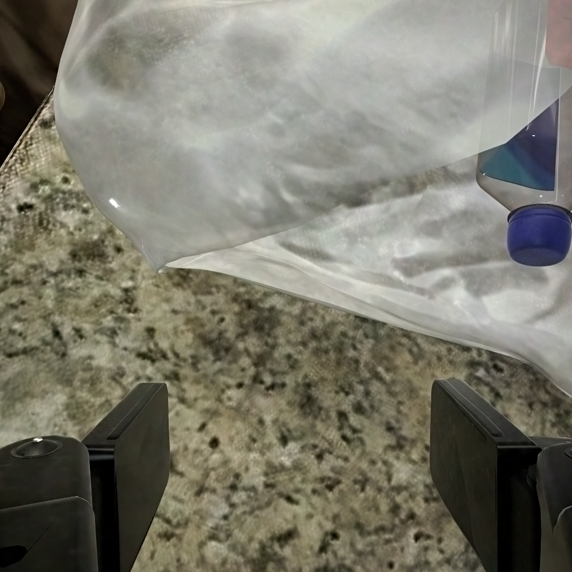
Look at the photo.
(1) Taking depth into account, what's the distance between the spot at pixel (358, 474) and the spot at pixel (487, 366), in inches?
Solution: Approx. 3.9in.
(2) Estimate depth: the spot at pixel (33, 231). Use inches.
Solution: Approx. 11.0in.
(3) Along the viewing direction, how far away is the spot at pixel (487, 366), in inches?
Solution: Approx. 11.8in.
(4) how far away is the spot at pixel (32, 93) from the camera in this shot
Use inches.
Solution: Approx. 30.7in.
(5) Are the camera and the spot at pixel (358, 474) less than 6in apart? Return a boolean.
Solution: False
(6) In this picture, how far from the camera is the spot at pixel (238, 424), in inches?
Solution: Approx. 10.7in.
